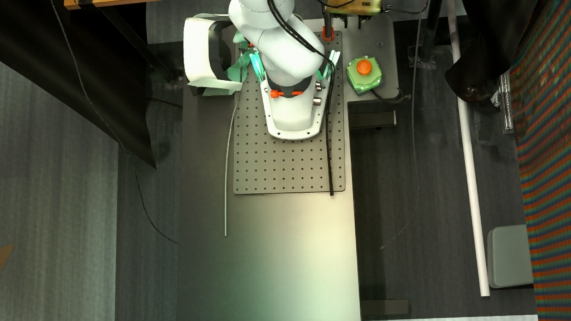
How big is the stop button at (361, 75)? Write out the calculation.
Physical size ~ 9.9 cm
Edges: (347, 82), (379, 67)
Size in the image = sqrt((379 - 347)**2 + (82 - 67)**2) = 35 px
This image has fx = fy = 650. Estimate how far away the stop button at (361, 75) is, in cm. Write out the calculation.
Depth = focal length * physical size / size in the image = 650 * 9.9 / 35 = 183.9 cm
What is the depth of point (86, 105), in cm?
206.6
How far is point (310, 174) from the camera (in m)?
1.747
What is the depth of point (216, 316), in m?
1.709
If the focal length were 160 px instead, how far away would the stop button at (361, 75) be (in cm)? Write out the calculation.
Depth = focal length * physical size / size in the image = 160 * 9.9 / 35 = 45.3 cm
